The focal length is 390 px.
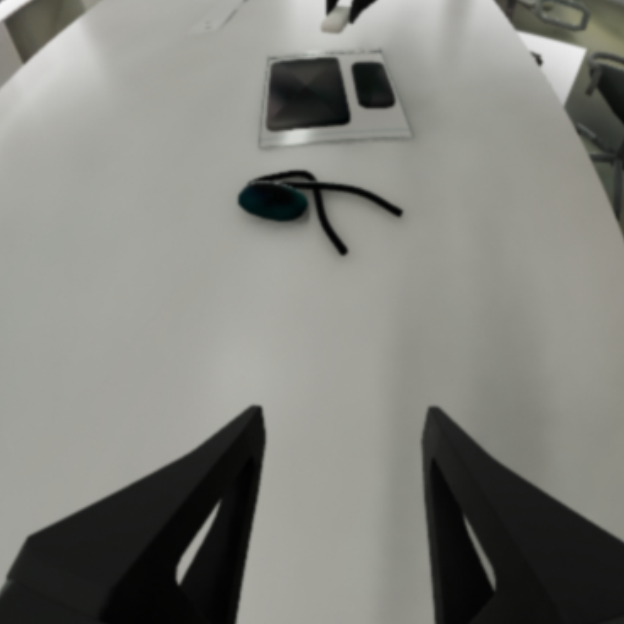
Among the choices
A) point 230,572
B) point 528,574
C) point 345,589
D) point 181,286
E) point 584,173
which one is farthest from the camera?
point 584,173

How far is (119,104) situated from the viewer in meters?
0.495

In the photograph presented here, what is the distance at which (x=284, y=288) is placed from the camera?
31.8 cm

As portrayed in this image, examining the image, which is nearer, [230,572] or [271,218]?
[230,572]

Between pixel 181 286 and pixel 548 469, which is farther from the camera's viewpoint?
pixel 181 286

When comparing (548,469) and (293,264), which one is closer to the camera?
(548,469)

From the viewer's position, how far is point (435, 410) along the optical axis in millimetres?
98

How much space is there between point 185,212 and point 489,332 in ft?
0.986

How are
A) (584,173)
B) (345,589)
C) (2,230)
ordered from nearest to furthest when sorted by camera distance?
(345,589)
(584,173)
(2,230)

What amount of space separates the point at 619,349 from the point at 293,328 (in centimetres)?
28.1

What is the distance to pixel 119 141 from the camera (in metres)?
0.444

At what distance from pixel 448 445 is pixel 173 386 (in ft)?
0.824

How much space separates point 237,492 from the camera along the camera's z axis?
0.095 m

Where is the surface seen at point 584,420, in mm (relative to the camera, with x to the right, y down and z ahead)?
(207, 86, 243)

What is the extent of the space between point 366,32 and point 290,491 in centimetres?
66.6

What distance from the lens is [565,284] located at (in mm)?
298

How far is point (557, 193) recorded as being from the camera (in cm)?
34.8

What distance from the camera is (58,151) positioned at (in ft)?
1.503

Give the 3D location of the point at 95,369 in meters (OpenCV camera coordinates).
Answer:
(-0.185, 0.048, 0.299)

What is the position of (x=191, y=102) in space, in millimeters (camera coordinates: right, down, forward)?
(-170, -281, 467)

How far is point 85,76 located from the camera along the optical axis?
0.574 metres

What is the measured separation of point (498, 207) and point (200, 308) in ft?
0.954

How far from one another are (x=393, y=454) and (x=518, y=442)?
0.093m
